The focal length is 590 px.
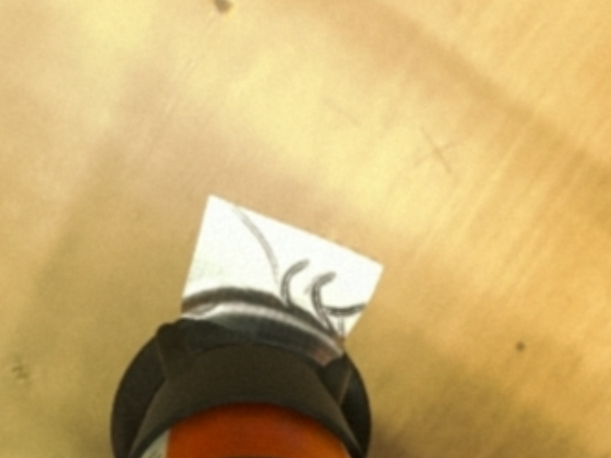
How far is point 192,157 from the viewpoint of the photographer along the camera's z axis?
21.8cm

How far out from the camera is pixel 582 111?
24.0 cm

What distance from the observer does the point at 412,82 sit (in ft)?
0.753

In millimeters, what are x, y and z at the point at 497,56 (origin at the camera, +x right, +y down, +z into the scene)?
(62, -55, 234)

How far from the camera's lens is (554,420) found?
0.246m

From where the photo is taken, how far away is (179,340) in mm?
210

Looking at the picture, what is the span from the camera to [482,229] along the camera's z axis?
0.237 metres

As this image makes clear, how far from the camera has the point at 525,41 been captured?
0.235 m

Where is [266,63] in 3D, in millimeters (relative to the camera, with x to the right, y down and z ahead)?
(-18, -54, 221)

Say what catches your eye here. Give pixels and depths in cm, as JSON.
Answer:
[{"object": "black holder", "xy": [255, 324], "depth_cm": 21.7}]

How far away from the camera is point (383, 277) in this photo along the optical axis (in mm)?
232
